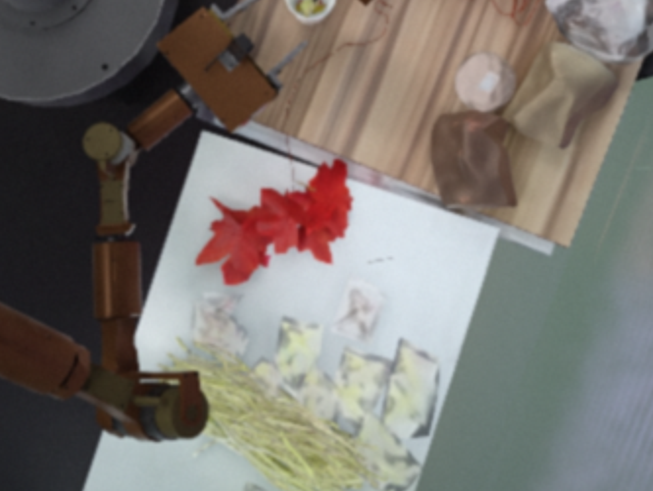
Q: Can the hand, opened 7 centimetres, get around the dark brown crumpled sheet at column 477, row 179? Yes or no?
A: no
